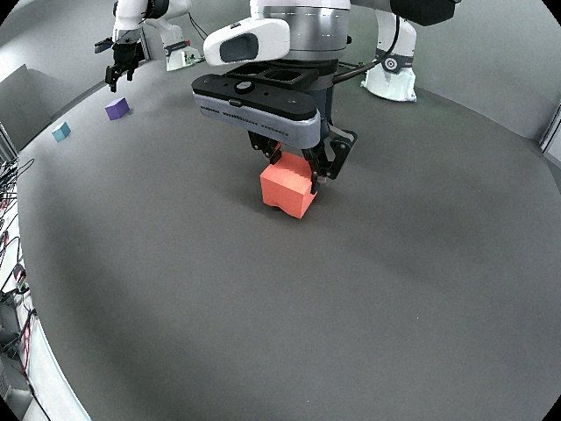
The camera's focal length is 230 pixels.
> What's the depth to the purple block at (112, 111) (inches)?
24.6 inches
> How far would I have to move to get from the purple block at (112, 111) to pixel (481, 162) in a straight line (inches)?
44.9 inches
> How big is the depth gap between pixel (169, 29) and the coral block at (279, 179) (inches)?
19.3 inches
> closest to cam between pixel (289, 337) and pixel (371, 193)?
pixel (289, 337)
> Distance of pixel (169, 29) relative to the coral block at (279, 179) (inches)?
43.8 inches
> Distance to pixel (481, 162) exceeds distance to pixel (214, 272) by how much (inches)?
4.7 inches
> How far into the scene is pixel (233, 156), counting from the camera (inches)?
17.1 inches
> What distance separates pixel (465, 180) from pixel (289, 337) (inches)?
17.6 inches
